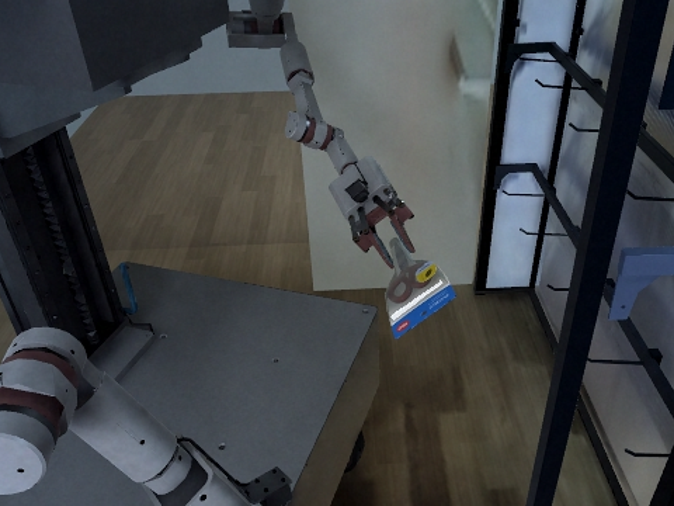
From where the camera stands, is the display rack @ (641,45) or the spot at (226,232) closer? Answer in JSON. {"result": "display rack @ (641,45)"}
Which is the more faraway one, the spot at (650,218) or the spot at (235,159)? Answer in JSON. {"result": "spot at (235,159)"}
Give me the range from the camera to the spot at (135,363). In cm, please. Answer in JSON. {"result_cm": 107.5}
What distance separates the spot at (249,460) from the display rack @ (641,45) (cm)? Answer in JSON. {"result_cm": 73.8}
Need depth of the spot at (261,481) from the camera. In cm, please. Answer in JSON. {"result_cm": 51.9}
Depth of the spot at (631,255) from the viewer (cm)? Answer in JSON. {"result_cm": 47.9}
